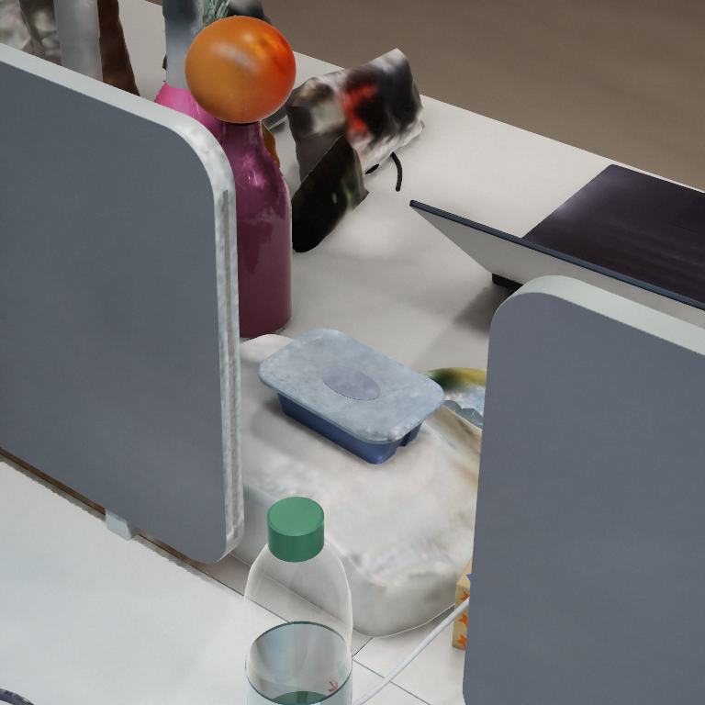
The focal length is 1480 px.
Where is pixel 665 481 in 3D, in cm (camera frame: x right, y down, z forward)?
(14.6, 6.0, 68.9)

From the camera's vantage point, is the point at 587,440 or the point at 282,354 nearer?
the point at 587,440

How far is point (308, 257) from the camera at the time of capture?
4.433 ft

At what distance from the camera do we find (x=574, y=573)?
29.84 inches

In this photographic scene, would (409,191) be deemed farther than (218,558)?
Yes

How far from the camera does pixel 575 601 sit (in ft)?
2.519

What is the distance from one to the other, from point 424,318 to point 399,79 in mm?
338

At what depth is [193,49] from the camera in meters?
1.120

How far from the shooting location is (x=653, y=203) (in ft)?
4.604

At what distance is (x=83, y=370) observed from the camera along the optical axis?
0.975 metres

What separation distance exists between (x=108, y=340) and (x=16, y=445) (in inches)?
7.01

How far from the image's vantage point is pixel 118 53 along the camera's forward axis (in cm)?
148.1

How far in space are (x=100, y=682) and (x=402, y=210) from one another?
630 mm

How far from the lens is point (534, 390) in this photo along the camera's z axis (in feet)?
2.340

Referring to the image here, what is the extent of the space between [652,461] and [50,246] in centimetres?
42.7

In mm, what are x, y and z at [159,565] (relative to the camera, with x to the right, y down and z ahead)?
(-133, 147, 1023)

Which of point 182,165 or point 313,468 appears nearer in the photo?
point 182,165

